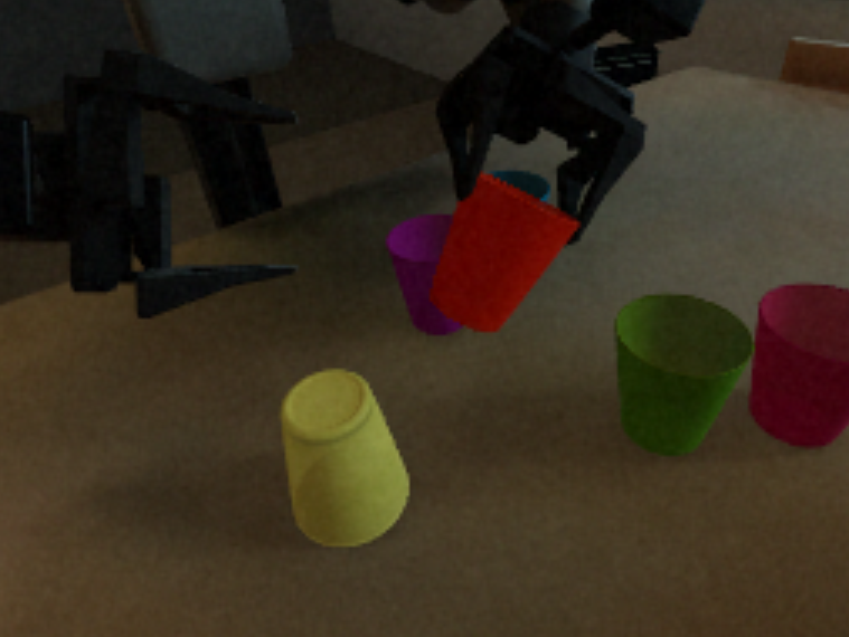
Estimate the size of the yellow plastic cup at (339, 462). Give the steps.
Actual size ≈ 10.6 cm
Opposite edges: (311, 375), (366, 542)
Apparent size = √((366 - 311)² + (542 - 375)²) = 176 px
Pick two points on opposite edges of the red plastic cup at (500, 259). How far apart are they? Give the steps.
Actual size ≈ 6.1 cm
Opposite edges: (453, 224), (533, 284)
Apparent size = √((533 - 453)² + (284 - 224)²) = 100 px
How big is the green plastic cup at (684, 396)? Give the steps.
Actual size ≈ 10.1 cm
Opposite edges: (684, 295), (684, 452)
Apparent size = 452 - 295 = 157 px
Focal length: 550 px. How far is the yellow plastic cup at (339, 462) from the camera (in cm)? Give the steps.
Distance = focal length · actual size / apparent size = 550 · 10.6 / 176 = 33.1 cm
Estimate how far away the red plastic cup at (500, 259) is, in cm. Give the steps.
Distance = focal length · actual size / apparent size = 550 · 6.1 / 100 = 33.5 cm
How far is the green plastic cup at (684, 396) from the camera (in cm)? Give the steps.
Distance = focal length · actual size / apparent size = 550 · 10.1 / 157 = 35.4 cm
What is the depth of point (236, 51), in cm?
65.7
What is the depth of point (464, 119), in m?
0.35
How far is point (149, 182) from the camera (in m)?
0.30
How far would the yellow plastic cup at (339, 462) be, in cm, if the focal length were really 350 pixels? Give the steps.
Distance = focal length · actual size / apparent size = 350 · 10.6 / 176 = 21.1 cm
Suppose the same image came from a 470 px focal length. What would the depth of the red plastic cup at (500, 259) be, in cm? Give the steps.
Distance = focal length · actual size / apparent size = 470 · 6.1 / 100 = 28.7 cm
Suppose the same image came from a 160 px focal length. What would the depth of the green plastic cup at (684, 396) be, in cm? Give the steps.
Distance = focal length · actual size / apparent size = 160 · 10.1 / 157 = 10.3 cm
